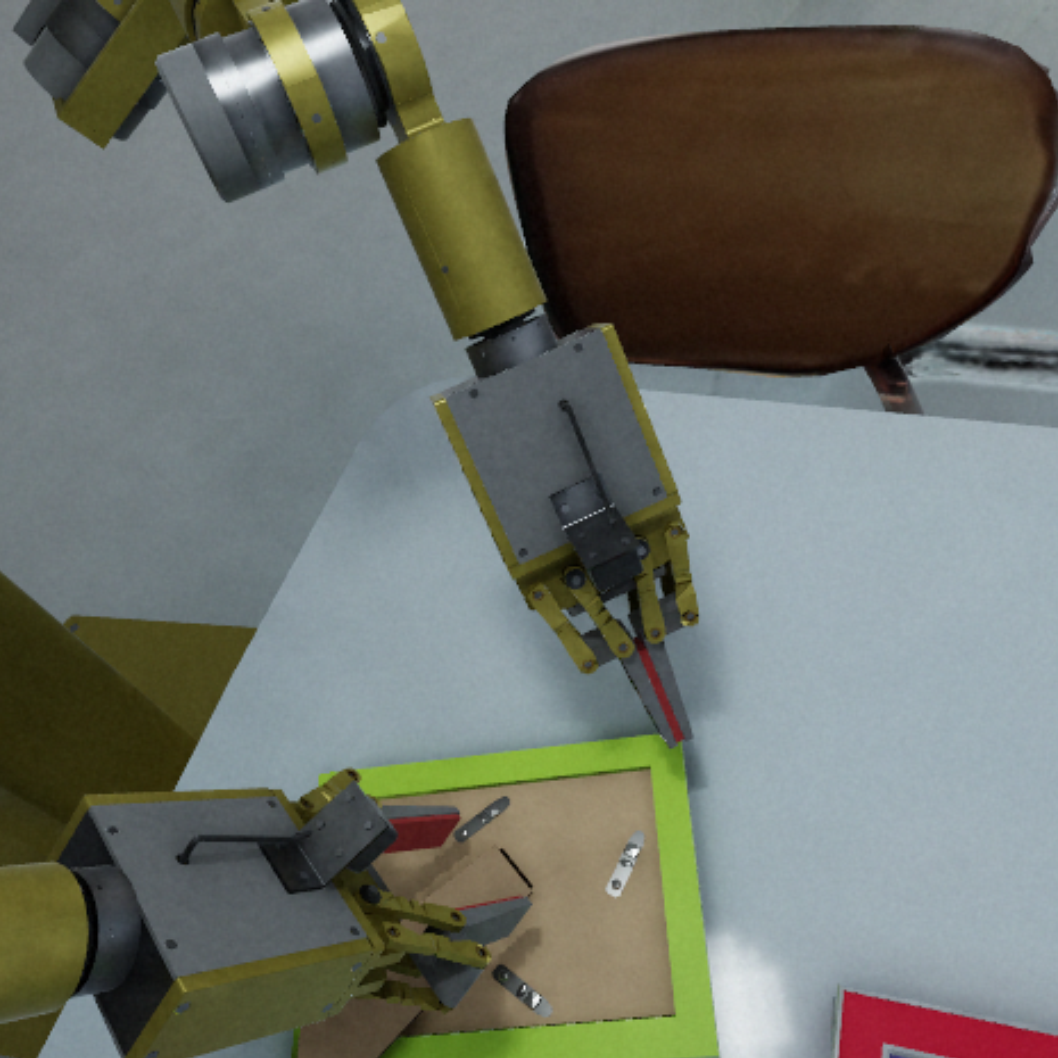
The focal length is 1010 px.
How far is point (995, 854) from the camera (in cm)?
52.4
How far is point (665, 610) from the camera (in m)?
0.52
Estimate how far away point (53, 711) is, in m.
0.86
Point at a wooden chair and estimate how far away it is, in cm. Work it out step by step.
Position in the image: (665, 215)
Endpoints: (509, 183), (1041, 231)
Size in pixels = sqrt((1041 - 509)**2 + (231 - 183)**2) = 534 px
Real size ~ 42.7 cm
Distance = focal length * real size / size in pixels = 1010 * 42.7 / 534 = 80.8 cm
